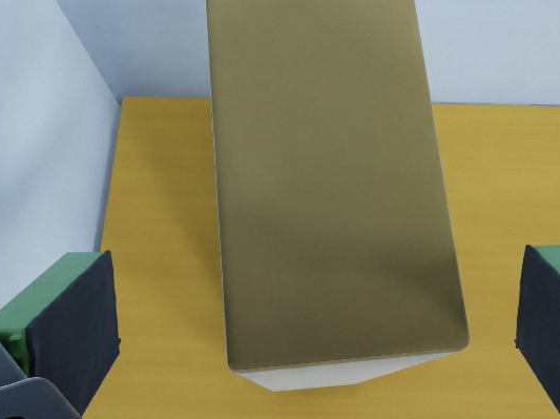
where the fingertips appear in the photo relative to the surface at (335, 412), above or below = Above.
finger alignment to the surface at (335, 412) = Right: 1.9 cm, then down: 12.8 cm.
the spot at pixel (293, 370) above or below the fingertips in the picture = Below.
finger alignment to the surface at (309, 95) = Left: 0.1 cm, then up: 4.3 cm.
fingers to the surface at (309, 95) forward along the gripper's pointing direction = 1.2 cm.
